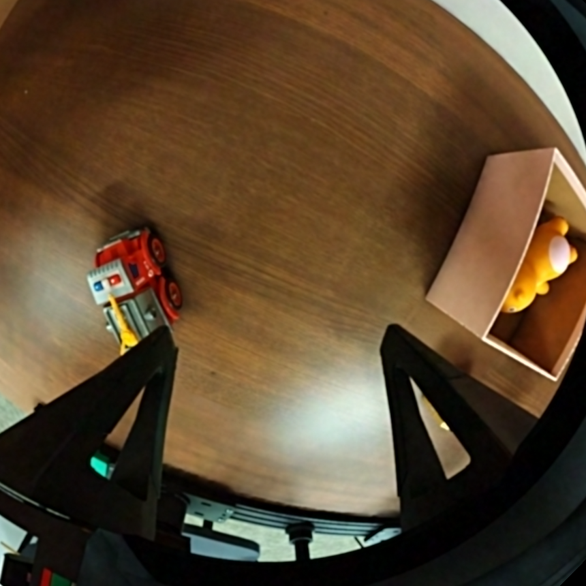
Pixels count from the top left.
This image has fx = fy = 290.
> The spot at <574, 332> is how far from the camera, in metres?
0.227
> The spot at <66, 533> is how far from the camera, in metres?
0.023
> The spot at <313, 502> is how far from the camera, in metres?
0.393
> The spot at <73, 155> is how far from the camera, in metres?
0.211
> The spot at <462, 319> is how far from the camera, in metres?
0.226
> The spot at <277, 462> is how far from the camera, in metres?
0.351
